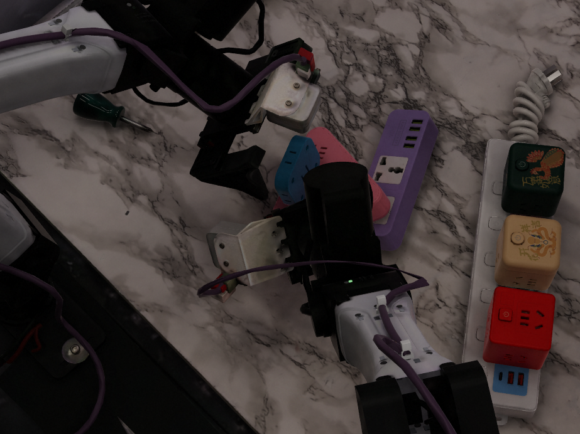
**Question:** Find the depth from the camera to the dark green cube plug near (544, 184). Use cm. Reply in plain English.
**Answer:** I'd say 134 centimeters.

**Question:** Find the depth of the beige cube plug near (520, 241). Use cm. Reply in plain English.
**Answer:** About 131 centimeters.

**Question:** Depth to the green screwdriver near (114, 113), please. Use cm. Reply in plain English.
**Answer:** 147 centimeters or so.

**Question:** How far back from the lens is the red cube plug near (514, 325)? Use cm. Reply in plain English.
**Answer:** Looks like 127 centimeters.

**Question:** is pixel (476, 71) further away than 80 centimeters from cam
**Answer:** Yes.

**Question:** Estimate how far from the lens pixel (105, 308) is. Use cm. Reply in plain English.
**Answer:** It's about 140 centimeters away.

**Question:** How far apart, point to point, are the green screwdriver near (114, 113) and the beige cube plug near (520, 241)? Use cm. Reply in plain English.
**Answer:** Somewhere around 47 centimeters.

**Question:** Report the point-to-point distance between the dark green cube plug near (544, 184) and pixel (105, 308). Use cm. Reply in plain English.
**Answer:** approx 48 centimeters

